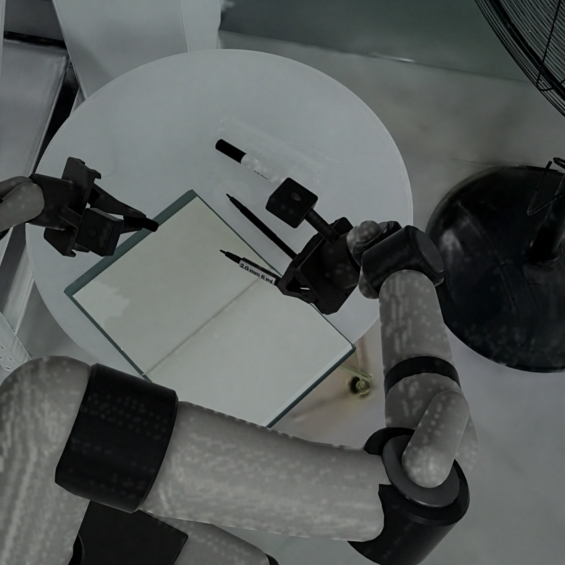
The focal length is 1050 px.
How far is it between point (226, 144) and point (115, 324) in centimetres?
28.3

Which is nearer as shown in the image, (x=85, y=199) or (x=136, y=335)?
(x=85, y=199)

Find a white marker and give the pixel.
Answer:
(256, 163)

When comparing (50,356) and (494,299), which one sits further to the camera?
(494,299)

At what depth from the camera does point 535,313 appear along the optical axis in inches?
76.87

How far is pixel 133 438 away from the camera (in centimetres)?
67.1

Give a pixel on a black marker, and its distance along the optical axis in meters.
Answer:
(253,268), 1.235 meters

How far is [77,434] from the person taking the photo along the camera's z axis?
66.3 cm

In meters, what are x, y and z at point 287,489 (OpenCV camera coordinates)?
(0.003, 0.140, 0.708)

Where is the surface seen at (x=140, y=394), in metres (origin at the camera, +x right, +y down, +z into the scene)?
(-0.094, 0.074, 0.689)

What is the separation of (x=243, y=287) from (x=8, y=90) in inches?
36.73

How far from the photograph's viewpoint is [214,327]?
127.3 centimetres

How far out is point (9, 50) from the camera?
204.5 centimetres

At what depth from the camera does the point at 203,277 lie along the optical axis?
51.38 inches

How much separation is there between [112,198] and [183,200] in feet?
0.609

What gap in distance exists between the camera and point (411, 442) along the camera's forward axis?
76.1cm

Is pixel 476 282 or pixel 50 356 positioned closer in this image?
pixel 50 356

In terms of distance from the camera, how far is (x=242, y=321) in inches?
50.19

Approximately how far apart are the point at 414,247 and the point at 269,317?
344mm
